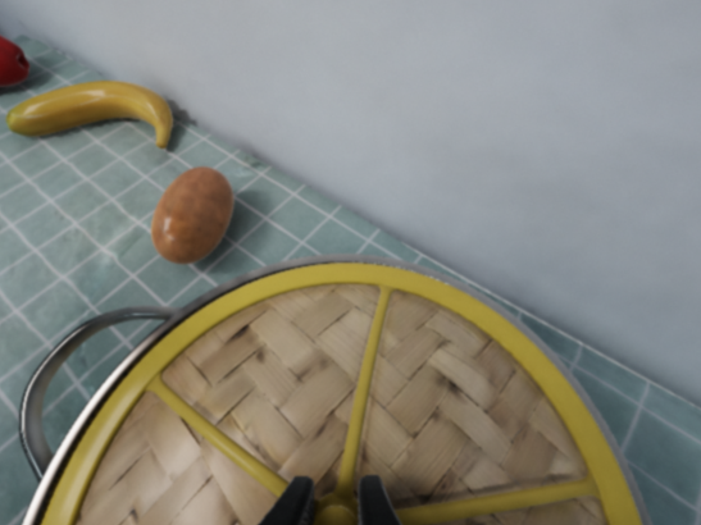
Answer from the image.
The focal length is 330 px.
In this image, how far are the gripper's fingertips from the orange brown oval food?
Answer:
23.1 cm
